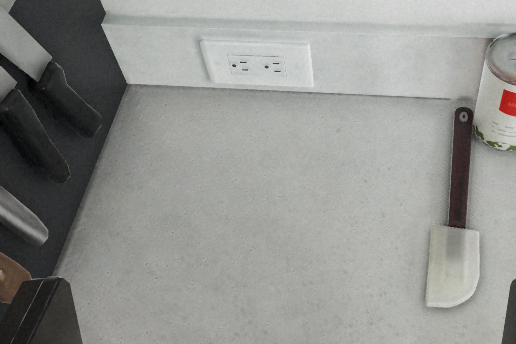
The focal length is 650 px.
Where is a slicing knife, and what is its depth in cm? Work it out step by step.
Position in the image: (85, 115)
Endpoints: (31, 84), (56, 63)
Apparent size = √((56 − 31)² + (84 − 63)²) = 33 px
Physical size ≈ 3.3 cm
Depth = focal length × physical size / apparent size = 650 × 3.3 / 33 = 65.0 cm
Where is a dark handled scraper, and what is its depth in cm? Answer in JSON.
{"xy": [462, 247], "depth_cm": 65.9}
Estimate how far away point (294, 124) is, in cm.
77.9
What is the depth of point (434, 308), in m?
0.63
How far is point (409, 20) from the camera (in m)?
0.72
